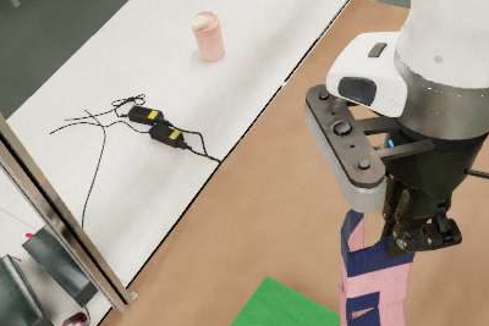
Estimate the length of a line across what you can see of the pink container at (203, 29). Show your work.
Real span ≈ 14.9 cm
Opposite edges: (201, 12), (217, 61)
Apparent span = sqrt((217 - 201)^2 + (61 - 12)^2) = 52 px
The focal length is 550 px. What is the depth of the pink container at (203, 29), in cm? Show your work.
Distance = focal length * real span / apparent span = 550 * 14.9 / 52 = 157.6 cm
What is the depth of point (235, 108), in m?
1.587
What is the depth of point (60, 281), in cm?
130.5
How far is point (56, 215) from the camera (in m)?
0.966
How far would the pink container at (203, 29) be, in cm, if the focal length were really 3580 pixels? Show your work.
Distance = focal length * real span / apparent span = 3580 * 14.9 / 52 = 1025.8 cm
